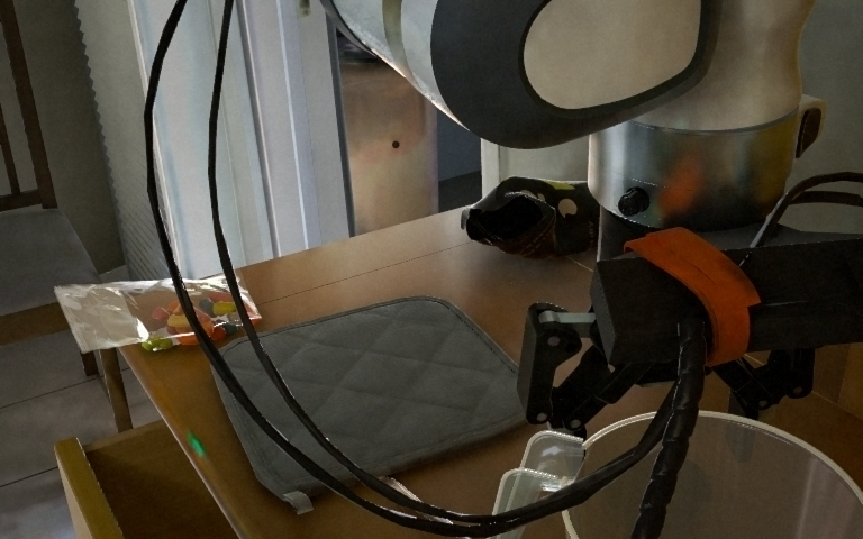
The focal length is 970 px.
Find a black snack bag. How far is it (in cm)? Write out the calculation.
Location: (509, 210)
Endpoints: (527, 258), (533, 177)
Apparent span = √((533 - 527)² + (258 - 177)²) = 81 px
True span ≈ 7.4 cm
Depth = focal length · true span / apparent span = 970 · 7.4 / 81 = 88.6 cm
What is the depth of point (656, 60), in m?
0.342
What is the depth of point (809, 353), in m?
0.493
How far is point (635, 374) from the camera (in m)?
0.483
